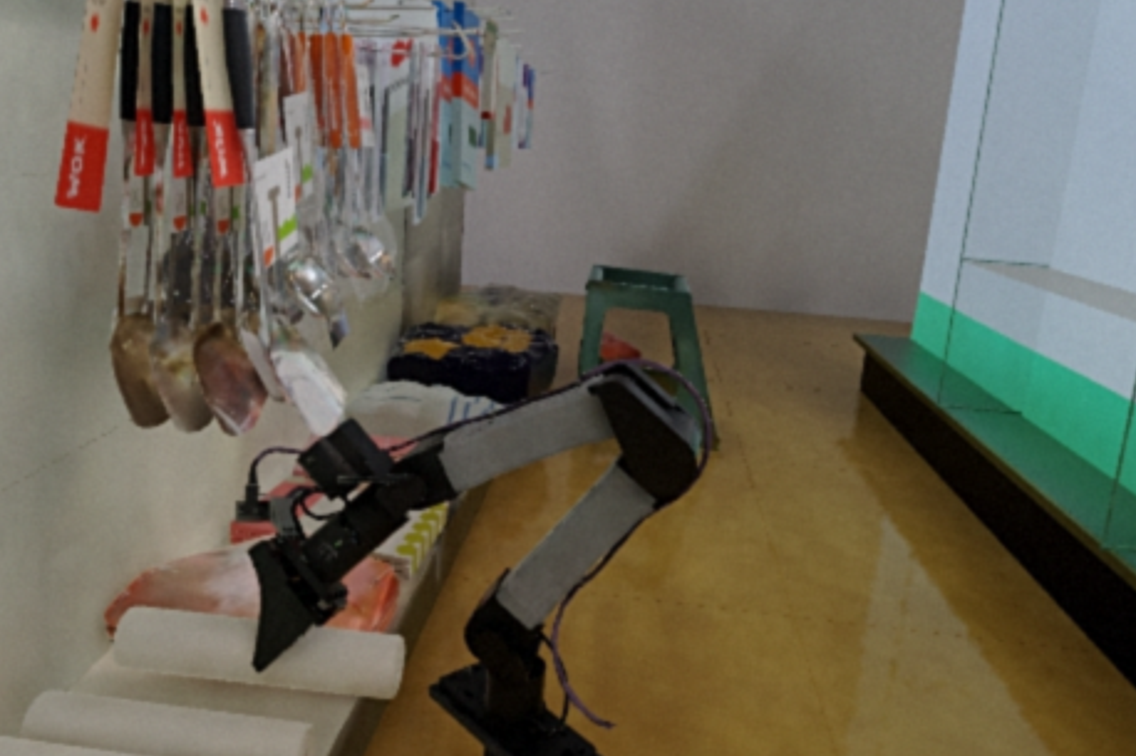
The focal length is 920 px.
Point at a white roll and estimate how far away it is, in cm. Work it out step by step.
Position in the image: (162, 633)
Edge pixels: (114, 635), (401, 668)
Size in the image = √((401 − 114)² + (668 − 635)²) = 289 px
Real size ≈ 29.3 cm
Distance = focal length × real size / size in the image = 920 × 29.3 / 289 = 93.3 cm
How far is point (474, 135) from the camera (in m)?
1.96
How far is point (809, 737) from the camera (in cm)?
123.7
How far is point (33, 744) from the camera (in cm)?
87.4
